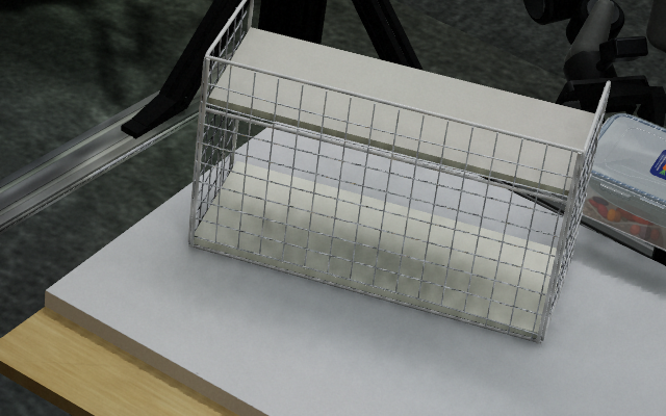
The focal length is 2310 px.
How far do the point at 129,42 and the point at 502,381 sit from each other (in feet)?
5.590

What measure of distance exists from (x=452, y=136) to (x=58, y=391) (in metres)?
0.476

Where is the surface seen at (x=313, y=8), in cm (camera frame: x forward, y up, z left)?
(385.3, 33.2, 3.2)

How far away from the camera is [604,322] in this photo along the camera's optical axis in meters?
2.471

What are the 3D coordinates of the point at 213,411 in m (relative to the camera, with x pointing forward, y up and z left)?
(2.319, -0.204, 0.120)

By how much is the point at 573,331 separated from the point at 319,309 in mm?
271

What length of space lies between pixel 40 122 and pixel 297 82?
136.6cm

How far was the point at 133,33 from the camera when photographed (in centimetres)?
395.3

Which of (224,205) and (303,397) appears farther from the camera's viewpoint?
(224,205)

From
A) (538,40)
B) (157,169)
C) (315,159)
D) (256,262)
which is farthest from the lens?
(538,40)

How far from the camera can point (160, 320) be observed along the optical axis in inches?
94.04

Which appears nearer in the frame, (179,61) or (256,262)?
(256,262)

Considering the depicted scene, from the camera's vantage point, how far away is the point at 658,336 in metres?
2.464

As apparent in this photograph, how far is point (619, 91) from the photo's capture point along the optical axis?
2634 millimetres

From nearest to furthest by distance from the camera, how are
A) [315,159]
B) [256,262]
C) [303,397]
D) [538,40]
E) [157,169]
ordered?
[303,397]
[256,262]
[315,159]
[157,169]
[538,40]

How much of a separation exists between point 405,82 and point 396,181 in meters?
0.219

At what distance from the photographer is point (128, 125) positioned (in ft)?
12.074

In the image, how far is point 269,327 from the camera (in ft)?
7.877

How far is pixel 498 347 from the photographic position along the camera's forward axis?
95.17 inches

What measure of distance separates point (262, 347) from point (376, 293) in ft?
0.504

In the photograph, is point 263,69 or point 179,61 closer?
point 263,69

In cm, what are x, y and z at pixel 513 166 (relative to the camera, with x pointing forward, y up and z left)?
(233.9, 4.2, -18.3)

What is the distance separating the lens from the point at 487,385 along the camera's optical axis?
7.766 feet
